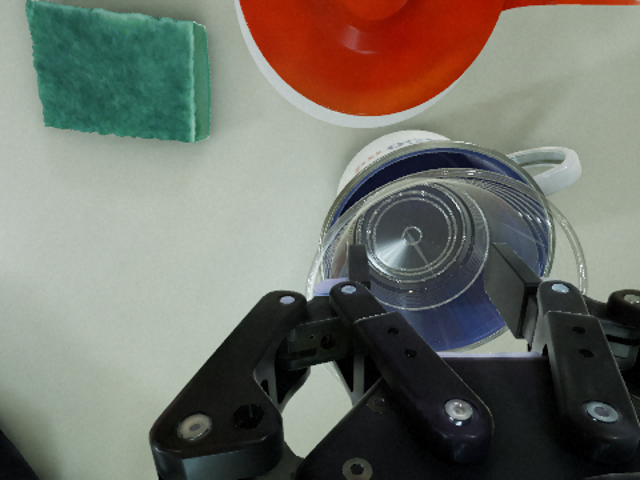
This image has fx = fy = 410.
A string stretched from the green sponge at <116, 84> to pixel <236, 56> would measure 6.3 cm.
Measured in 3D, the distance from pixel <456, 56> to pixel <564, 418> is 6.6 cm.
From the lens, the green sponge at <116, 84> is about 21.7 cm away.
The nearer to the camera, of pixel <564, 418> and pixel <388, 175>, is pixel <564, 418>.
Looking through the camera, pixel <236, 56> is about 22.6 cm away.
